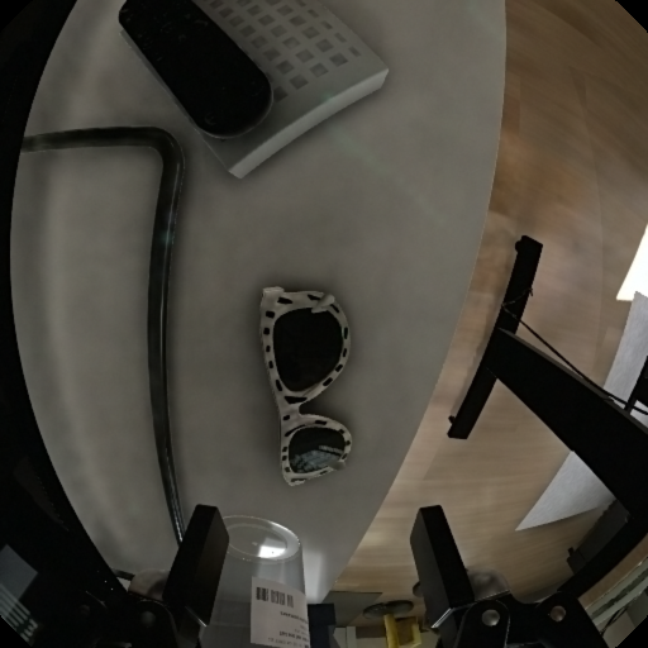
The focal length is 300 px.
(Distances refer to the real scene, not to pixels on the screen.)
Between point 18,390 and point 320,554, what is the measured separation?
27.3 cm

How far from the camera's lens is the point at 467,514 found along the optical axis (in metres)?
1.03

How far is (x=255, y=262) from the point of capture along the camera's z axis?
0.14m

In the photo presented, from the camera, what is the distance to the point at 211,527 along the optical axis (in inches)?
2.86

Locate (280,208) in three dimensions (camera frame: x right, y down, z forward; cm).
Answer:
(-2.1, -5.5, 13.5)

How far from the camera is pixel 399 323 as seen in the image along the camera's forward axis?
0.499ft

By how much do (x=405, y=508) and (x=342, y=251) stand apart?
1.18 meters

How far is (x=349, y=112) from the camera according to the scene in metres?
0.12

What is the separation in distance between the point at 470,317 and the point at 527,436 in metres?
0.59

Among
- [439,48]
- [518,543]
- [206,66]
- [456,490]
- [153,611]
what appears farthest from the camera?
[518,543]

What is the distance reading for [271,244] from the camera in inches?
5.52

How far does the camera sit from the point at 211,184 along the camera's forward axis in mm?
131

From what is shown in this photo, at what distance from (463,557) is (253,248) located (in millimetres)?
1840

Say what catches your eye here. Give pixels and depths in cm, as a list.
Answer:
- black remote (228, 106): 8.9 cm
- spotted sunglasses (319, 344): 14.4 cm

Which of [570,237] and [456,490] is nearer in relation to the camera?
[570,237]

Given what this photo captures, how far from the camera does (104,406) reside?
0.558ft

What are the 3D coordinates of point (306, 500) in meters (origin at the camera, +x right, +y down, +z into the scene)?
(-0.012, 0.128, 0.191)

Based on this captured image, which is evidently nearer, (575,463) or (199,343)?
(199,343)
